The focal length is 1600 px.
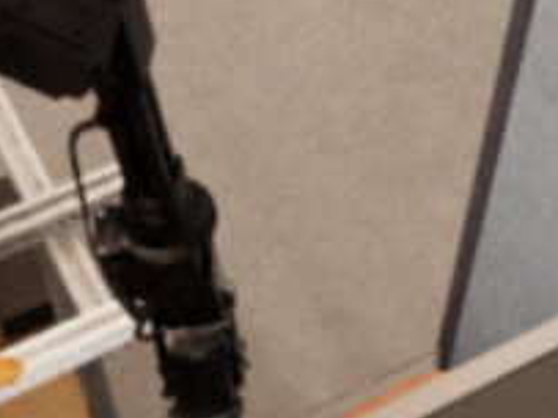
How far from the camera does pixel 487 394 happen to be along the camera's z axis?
0.46 meters

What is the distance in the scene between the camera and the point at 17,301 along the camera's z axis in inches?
55.06

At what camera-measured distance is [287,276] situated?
5.368 feet

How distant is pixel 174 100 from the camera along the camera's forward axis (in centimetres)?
175.3

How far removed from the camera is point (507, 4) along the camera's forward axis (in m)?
1.81

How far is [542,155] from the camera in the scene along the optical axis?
985mm

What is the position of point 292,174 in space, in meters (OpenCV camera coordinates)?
(0.015, -0.036, 1.698)

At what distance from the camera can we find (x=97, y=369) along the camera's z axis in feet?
4.02

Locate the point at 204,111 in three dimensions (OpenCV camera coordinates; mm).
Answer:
(-79, -105, 1744)

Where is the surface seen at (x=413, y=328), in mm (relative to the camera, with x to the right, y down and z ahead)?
(133, 119, 1600)

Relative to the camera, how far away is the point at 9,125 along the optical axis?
1041 millimetres

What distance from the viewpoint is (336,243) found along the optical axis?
1654 millimetres
